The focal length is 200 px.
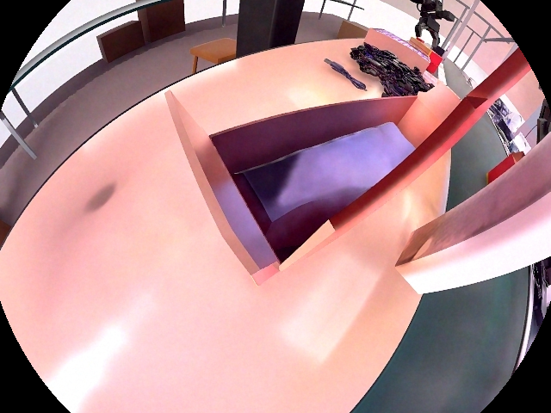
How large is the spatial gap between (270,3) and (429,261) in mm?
718

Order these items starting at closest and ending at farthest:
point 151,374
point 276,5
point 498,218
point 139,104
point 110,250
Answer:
point 498,218, point 151,374, point 110,250, point 139,104, point 276,5

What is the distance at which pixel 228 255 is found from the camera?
0.122 m

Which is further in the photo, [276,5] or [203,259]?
[276,5]

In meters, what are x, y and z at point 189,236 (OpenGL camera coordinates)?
(-0.056, -0.020, -0.123)

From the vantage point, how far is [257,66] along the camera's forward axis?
0.757 ft

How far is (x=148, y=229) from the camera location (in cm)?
12.0

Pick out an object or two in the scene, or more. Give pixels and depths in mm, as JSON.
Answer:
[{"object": "white beam", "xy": [460, 248], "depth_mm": 77}, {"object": "open red box", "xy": [232, 154], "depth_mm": 69}]

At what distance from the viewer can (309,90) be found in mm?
218

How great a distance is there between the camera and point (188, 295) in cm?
10.7

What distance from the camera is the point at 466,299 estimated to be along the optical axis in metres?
0.133

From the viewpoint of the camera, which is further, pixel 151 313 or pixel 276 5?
pixel 276 5

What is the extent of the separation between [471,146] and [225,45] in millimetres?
1252

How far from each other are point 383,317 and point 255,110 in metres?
0.213

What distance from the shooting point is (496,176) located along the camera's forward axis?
20.9 cm

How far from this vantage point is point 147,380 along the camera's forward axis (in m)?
0.075

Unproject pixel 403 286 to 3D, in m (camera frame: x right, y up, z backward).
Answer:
(0.100, -0.063, -0.126)

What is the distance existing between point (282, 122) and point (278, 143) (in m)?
0.011
